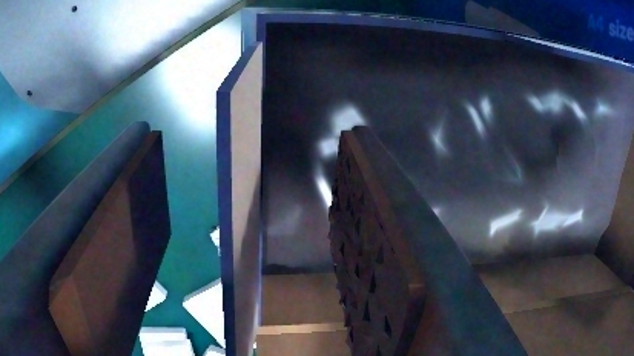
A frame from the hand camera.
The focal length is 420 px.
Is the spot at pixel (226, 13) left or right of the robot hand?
Left.
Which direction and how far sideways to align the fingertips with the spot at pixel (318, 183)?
1.5 cm right.
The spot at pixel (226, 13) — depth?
Around 38.2 cm.
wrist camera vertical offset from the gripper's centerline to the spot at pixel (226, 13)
1.4 cm up.
